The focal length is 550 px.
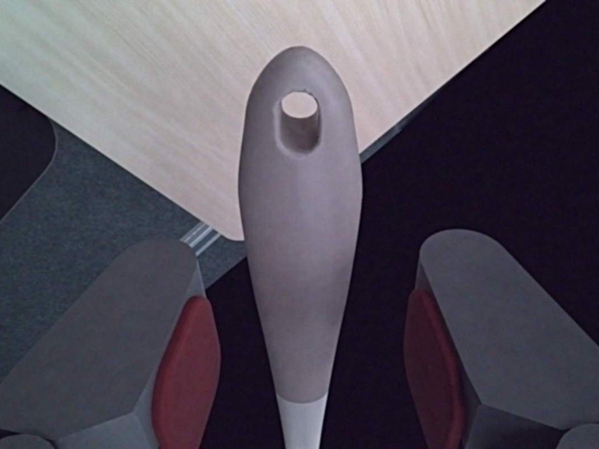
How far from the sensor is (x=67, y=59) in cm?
34.7

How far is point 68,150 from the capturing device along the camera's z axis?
1.150 meters

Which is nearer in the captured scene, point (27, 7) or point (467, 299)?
point (467, 299)

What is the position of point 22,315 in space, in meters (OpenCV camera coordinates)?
(-0.701, 0.231, 1.405)

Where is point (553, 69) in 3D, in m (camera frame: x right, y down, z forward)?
(0.634, -0.387, 1.366)

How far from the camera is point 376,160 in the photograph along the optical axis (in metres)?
1.557

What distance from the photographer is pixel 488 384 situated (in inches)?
3.70

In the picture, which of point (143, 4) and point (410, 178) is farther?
point (410, 178)

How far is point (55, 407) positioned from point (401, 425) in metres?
1.214

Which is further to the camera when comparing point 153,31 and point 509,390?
point 153,31

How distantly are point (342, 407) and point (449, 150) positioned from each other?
2.319 ft

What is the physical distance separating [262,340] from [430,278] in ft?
4.652

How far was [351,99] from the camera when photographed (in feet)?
1.550

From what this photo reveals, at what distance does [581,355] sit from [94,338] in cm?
9.0

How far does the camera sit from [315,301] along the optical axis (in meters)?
0.136

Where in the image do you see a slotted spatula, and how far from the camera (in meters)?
(303,203), 0.112 meters

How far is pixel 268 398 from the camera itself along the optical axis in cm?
139.5

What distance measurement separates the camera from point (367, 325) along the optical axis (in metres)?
1.360
